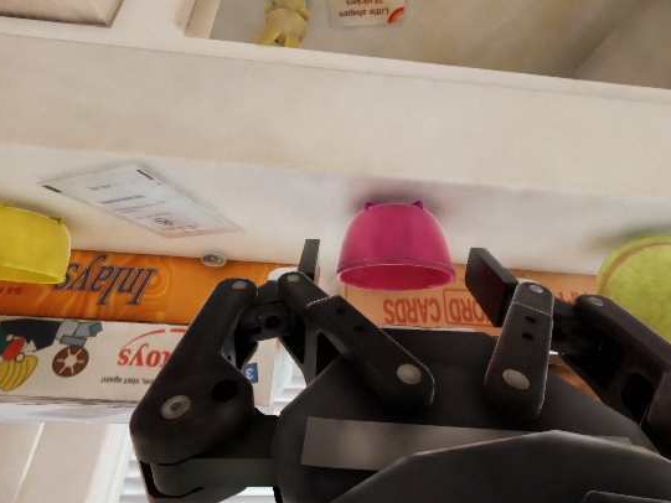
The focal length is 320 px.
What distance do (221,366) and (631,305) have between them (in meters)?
0.201

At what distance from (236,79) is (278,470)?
0.151m

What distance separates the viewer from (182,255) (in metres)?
0.267

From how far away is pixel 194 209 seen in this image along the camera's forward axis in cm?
17.2

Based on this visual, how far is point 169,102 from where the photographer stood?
0.455 ft

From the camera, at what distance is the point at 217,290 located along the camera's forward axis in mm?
110

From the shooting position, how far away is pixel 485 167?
140 mm

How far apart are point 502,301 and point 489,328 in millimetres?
122

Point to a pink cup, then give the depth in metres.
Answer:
[382, 260], 0.135 metres

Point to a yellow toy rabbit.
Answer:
[278, 24]

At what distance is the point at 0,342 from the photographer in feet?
0.765

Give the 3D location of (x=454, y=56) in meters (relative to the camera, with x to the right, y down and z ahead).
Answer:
(0.194, -0.320, 0.480)

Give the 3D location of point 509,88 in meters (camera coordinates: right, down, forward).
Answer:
(0.091, -0.086, 0.156)

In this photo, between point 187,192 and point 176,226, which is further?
point 176,226

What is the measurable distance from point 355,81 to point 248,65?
0.174 feet

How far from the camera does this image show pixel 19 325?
0.777 ft

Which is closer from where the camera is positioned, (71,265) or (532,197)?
(532,197)

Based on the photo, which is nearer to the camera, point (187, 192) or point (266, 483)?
point (266, 483)

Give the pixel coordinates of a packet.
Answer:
(156, 201)

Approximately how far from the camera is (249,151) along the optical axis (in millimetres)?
134
